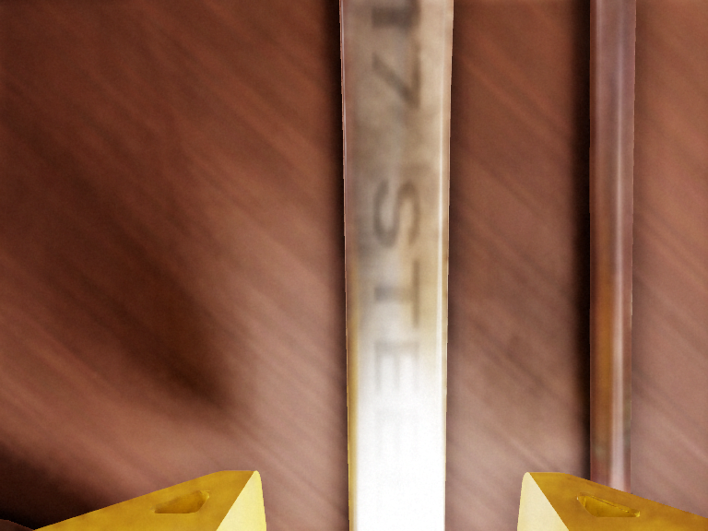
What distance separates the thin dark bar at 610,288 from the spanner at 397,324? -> approximately 2.8cm
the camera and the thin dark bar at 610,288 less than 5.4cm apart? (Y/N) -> N
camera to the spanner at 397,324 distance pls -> approximately 9.1cm
